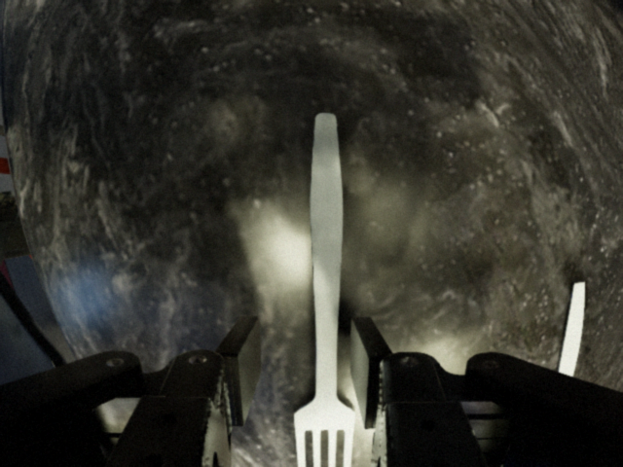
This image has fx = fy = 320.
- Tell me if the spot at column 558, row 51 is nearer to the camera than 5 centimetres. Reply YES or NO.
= NO
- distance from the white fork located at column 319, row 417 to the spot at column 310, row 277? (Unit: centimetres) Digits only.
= 6.0
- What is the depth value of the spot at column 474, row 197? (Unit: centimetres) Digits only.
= 11.6
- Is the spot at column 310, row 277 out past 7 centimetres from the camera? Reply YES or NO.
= YES
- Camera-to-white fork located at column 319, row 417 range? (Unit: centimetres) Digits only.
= 11.9
